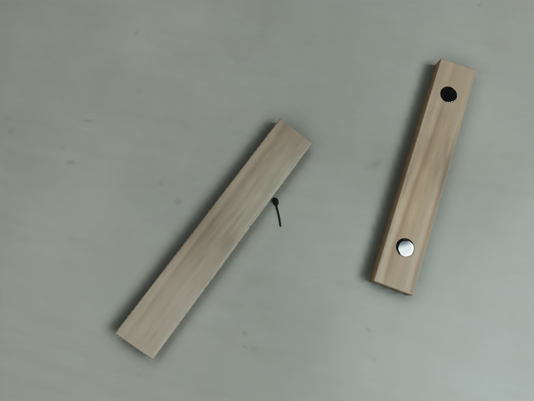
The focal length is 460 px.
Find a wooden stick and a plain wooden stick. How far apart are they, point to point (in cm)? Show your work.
Wooden stick: pixel (445, 91), depth ≈ 21.2 cm
Plain wooden stick: pixel (177, 294), depth ≈ 18.2 cm
Offset across the image ≈ 14.5 cm
Depth offset = 21.2 − 18.2 = 3.0 cm
Total distance = √(offset across the image² + depth offset²) = √(14.5² + 3.0²) = 14.8 cm
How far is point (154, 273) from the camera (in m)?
0.189
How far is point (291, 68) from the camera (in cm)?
21.4
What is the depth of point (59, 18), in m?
0.207
